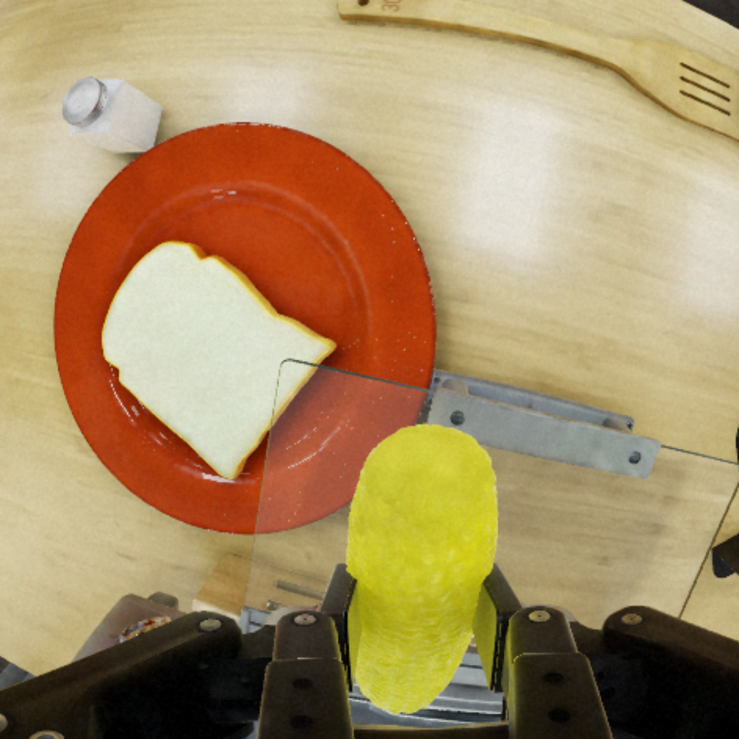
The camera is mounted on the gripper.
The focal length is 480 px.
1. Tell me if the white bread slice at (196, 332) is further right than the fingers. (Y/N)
N
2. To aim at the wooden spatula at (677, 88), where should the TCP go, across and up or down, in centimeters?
About 18.1 centimetres to the right and 26.4 centimetres up.
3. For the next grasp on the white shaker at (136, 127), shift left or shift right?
From what I can see, left.
